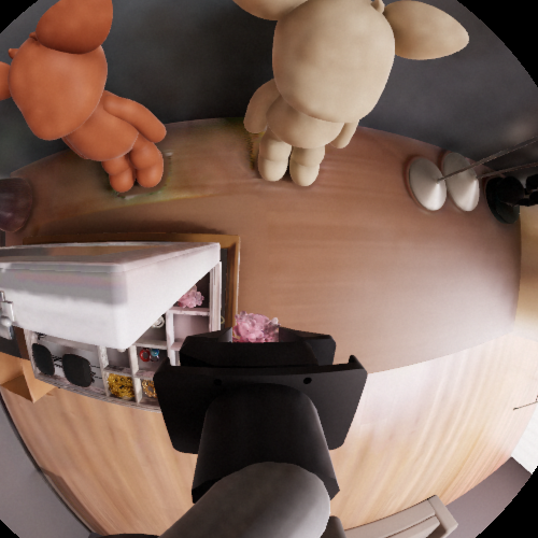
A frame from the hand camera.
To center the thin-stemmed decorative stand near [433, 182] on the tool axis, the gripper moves 29.1 centimeters to the right and 17.6 centimeters up.
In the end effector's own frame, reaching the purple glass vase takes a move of 41.8 centimeters to the left, 14.4 centimeters up and 7.5 centimeters forward.
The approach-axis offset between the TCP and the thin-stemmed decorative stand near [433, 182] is 12.4 centimeters.
